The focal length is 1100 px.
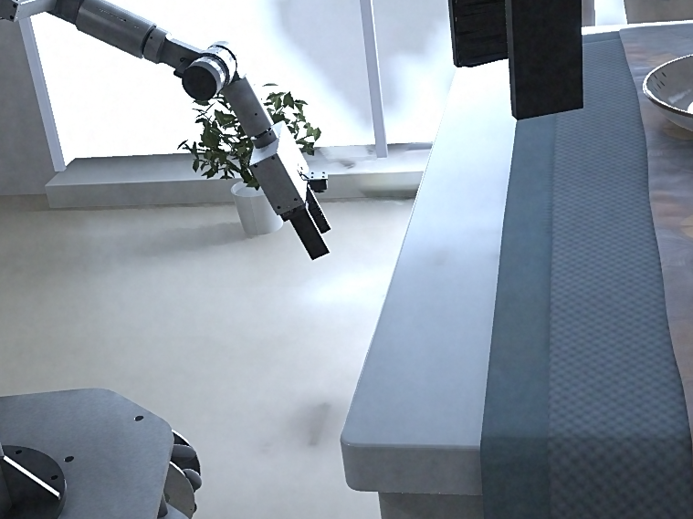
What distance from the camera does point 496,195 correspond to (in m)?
0.887

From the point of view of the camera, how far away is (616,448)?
0.572 metres

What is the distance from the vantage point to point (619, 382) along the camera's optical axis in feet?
2.043

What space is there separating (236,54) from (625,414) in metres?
1.014

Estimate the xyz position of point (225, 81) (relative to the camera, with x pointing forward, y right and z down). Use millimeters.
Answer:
(1474, -163, -239)

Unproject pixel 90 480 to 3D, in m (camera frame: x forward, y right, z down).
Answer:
(1.343, -0.312, 0.269)

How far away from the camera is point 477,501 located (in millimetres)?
624

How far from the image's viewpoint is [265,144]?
60.70 inches

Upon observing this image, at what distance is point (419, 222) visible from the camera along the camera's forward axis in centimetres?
85.8

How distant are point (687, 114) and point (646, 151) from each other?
4.9 cm

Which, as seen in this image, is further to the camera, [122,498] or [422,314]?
[122,498]

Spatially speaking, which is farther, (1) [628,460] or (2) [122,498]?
(2) [122,498]

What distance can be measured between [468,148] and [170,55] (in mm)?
625

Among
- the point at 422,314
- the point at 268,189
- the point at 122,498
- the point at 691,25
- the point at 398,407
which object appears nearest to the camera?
the point at 398,407

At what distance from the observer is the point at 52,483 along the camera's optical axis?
1327 mm

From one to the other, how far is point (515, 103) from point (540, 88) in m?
0.012

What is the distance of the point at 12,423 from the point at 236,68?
56.7 cm

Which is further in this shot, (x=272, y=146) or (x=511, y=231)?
(x=272, y=146)

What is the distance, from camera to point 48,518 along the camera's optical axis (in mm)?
1268

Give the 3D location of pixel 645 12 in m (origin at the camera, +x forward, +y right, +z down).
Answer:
(1.377, 0.372, -0.308)

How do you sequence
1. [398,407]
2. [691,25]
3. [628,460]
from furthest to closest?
[691,25] > [398,407] > [628,460]

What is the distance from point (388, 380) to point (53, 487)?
0.788 metres

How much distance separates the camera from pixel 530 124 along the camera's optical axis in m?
1.022
